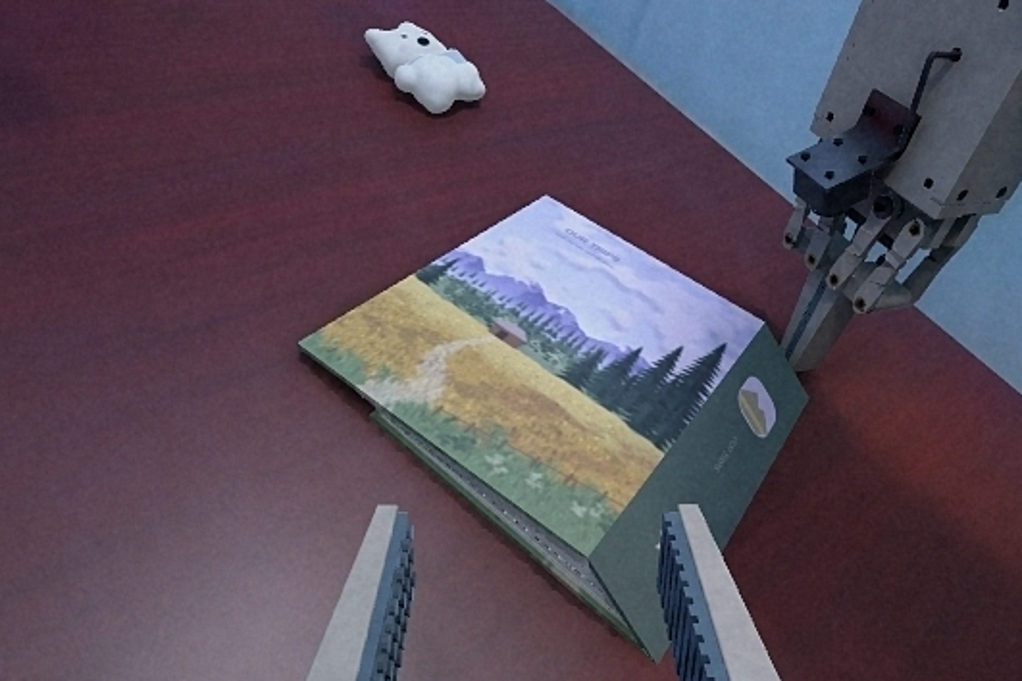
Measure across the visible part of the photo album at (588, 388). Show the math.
Physical size ≈ 18.1 cm
Edge pixels: (438, 259), (740, 519)
Apparent size = √((740 − 438)² + (519 − 259)²) = 399 px
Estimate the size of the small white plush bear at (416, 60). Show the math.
Physical size ≈ 7.1 cm
Edge pixels: (374, 28), (468, 99)
Apparent size = √((468 − 374)² + (99 − 28)²) = 118 px
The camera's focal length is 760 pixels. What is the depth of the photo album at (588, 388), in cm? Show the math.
Depth = focal length × physical size / apparent size = 760 × 18.1 / 399 = 34.5 cm
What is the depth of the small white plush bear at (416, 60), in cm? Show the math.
Depth = focal length × physical size / apparent size = 760 × 7.1 / 118 = 45.7 cm
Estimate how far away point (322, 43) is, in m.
0.481
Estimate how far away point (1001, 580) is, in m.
0.357
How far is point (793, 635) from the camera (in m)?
0.296
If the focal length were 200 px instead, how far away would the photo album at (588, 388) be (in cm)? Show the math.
Depth = focal length × physical size / apparent size = 200 × 18.1 / 399 = 9.1 cm
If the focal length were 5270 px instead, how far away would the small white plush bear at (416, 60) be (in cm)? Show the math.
Depth = focal length × physical size / apparent size = 5270 × 7.1 / 118 = 317.1 cm
